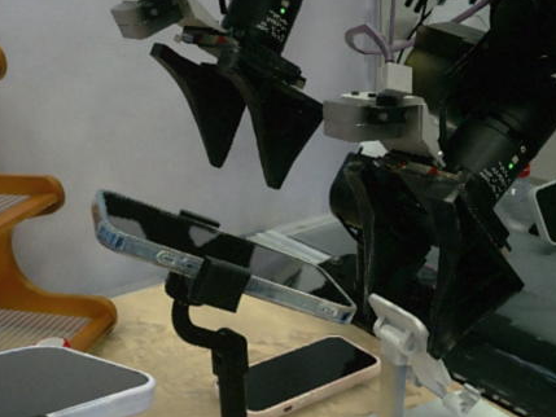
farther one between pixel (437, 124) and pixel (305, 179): pixel (305, 179)
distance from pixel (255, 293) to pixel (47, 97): 548 mm
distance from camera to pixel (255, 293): 373 mm
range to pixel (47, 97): 829 mm
